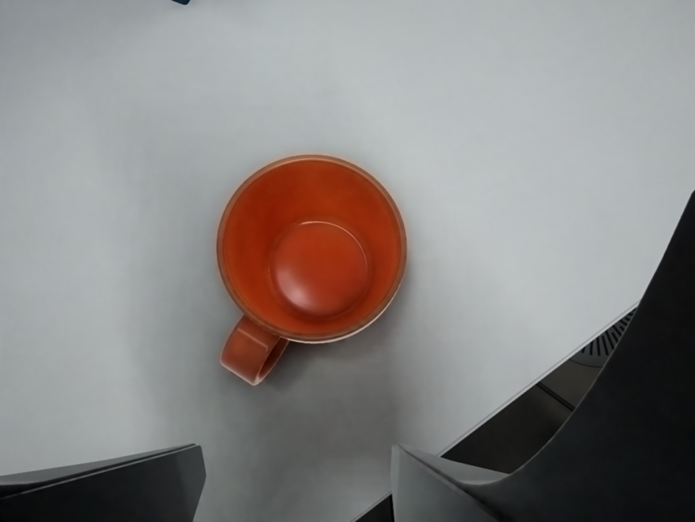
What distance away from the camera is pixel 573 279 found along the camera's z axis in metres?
0.189

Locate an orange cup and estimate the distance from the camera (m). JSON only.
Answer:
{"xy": [326, 247], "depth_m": 0.188}

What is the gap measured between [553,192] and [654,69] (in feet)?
0.242

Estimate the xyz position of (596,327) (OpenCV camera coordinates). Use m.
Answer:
(0.096, 0.026, 0.185)

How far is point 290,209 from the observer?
18.2 cm

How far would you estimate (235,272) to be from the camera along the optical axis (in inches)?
6.28

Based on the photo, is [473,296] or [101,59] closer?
[473,296]

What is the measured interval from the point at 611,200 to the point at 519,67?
0.225 ft

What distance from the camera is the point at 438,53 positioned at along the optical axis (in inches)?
8.23

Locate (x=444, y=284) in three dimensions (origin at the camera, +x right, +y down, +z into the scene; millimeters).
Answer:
(38, 9, 188)

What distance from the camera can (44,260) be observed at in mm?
190

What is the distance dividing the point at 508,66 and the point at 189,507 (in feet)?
0.658

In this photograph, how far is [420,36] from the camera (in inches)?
8.29

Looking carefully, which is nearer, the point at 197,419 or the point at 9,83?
the point at 197,419

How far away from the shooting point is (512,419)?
0.805 m

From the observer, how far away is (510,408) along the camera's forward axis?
2.654 ft

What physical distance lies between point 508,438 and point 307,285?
733 millimetres
